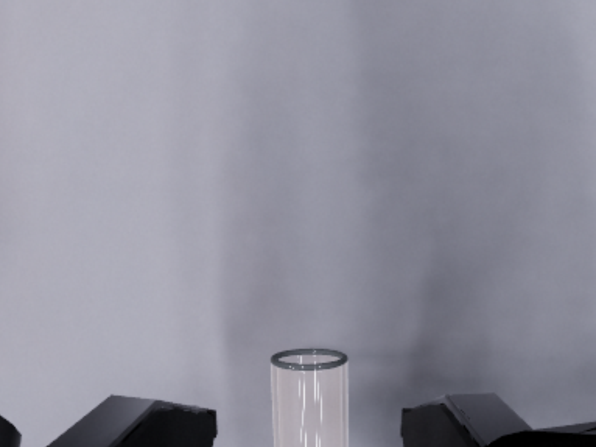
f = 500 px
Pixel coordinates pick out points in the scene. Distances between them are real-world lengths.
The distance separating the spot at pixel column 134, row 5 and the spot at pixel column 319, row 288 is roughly 3 in.
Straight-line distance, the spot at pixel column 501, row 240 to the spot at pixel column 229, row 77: 3 in.
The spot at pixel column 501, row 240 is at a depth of 4 in.
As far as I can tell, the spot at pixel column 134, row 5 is 4 in from the camera.
